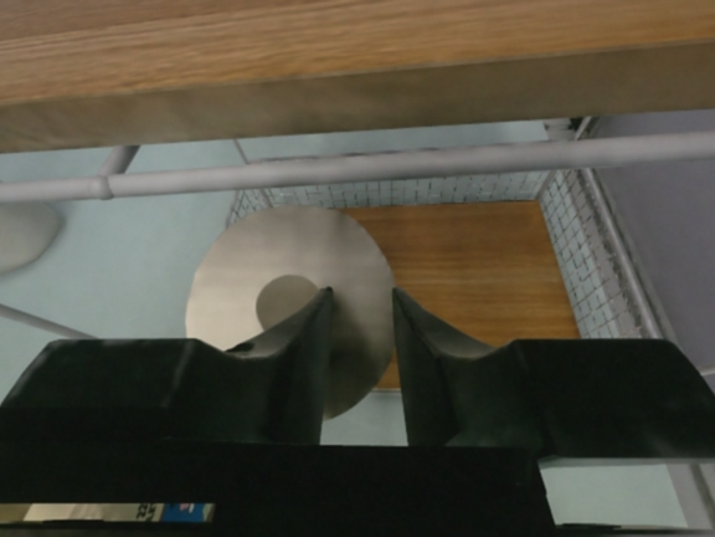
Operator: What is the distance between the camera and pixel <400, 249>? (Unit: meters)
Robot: 0.306 m
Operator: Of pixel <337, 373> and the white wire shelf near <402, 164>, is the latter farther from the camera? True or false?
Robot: false
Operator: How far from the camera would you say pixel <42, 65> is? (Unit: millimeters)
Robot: 53 mm
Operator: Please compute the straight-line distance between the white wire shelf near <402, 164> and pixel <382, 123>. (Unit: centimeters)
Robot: 0.8 cm
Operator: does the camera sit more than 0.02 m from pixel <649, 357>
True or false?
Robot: true
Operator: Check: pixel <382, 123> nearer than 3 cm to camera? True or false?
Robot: false
